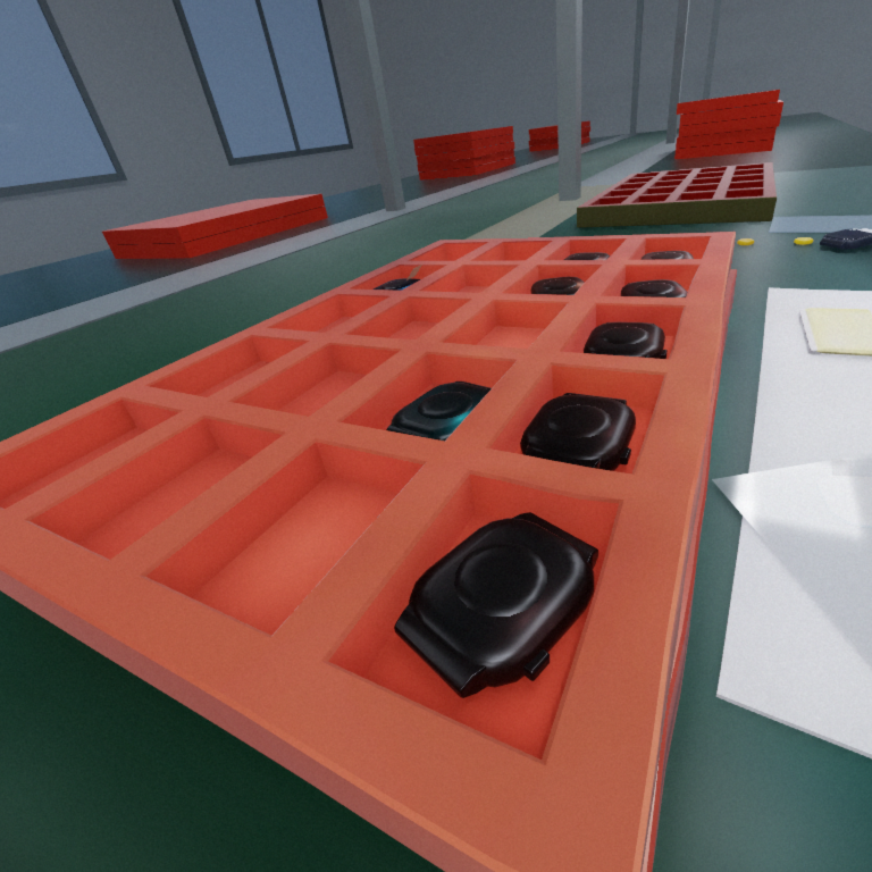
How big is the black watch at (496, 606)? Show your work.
Actual span ~ 5.4 cm
Opposite edges: (437, 674), (563, 530)
Span in the image = sqrt((563 - 437)**2 + (674 - 530)**2) = 191 px
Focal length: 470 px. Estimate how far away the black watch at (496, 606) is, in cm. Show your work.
Distance = focal length * actual span / span in the image = 470 * 5.4 / 191 = 13.3 cm
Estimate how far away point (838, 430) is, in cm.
25.4
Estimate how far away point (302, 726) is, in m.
0.094
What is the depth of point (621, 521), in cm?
13.0
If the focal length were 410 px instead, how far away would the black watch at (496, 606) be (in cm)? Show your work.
Distance = focal length * actual span / span in the image = 410 * 5.4 / 191 = 11.6 cm
